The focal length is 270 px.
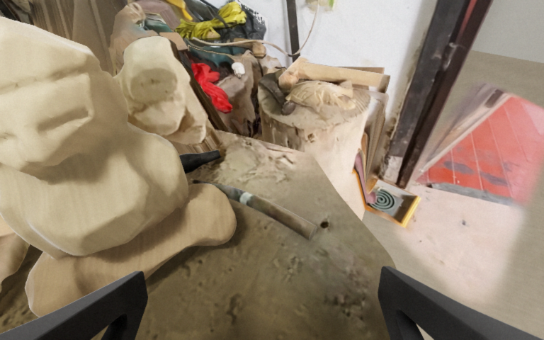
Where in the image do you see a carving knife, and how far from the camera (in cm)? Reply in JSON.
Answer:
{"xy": [265, 205], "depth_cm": 26.1}

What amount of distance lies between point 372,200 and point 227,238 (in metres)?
0.947

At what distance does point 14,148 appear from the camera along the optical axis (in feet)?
0.394

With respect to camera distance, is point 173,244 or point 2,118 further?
point 173,244

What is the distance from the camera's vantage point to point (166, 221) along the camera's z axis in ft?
0.699

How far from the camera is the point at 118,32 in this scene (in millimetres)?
630

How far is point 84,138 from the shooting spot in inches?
5.41

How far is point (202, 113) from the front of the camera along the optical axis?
33.6 cm

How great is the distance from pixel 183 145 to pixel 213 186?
0.382 feet

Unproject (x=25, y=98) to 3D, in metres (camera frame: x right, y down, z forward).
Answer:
(-0.103, -0.030, 0.115)

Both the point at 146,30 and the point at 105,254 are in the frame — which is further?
the point at 146,30

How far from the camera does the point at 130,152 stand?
0.545ft

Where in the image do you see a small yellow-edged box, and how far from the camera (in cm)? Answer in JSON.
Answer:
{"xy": [404, 201], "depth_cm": 105.4}

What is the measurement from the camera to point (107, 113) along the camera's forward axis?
5.87 inches

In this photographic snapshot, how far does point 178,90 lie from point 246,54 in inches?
21.05

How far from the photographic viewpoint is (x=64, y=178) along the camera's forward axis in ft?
0.473

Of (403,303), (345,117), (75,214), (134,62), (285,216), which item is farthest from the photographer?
(345,117)

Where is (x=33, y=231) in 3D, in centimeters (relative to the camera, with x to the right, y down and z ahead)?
(-13.7, 3.6, 15.8)
